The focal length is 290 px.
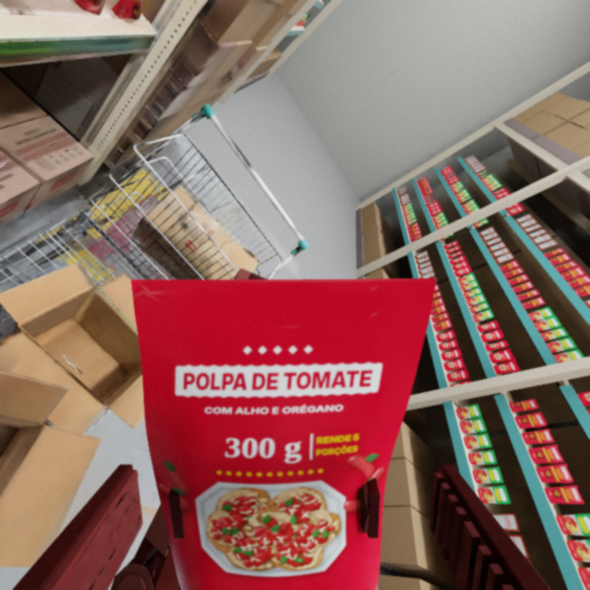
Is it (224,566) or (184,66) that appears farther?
(184,66)

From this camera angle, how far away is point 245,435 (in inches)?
4.37

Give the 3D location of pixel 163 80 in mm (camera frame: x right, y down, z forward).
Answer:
(-587, -957, 1306)

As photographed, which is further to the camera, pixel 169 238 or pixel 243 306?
pixel 169 238

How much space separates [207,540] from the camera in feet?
0.386

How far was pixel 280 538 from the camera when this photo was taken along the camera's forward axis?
0.377 feet

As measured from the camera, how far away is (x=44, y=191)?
117.6 centimetres

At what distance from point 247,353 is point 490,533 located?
8.2cm

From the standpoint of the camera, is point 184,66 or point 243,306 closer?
point 243,306

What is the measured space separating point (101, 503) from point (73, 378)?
834 millimetres

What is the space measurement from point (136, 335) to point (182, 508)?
34.83 inches

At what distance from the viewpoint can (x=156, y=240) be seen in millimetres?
1062

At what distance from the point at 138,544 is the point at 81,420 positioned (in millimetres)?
829

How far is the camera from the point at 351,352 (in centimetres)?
10.6

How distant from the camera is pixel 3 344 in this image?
2.135 ft

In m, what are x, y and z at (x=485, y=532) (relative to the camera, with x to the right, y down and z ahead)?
(0.046, 0.058, 0.071)

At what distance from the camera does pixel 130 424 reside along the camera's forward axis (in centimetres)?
75.7
